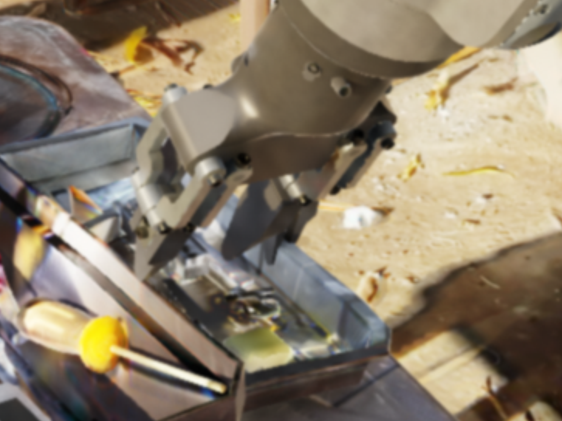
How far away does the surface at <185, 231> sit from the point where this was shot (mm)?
581
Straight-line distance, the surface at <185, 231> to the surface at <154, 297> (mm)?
106
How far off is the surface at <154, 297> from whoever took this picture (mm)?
681
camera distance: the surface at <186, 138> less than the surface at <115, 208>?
yes
